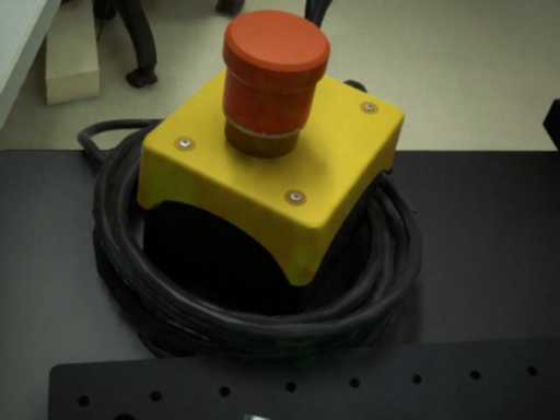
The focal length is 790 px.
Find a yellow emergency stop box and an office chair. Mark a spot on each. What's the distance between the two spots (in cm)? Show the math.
Yellow emergency stop box: at (244, 150), depth ≈ 30.9 cm
Office chair: at (139, 38), depth ≈ 169.2 cm
Gap across the image ≈ 44.5 cm
Depth gap = 169.2 − 30.9 = 138.3 cm
Straight-line distance = √(gap across the image² + depth gap²) = √(44.5² + 138.3²) = 145.3 cm
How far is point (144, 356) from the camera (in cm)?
31.6
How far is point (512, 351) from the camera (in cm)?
33.0
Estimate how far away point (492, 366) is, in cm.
32.3
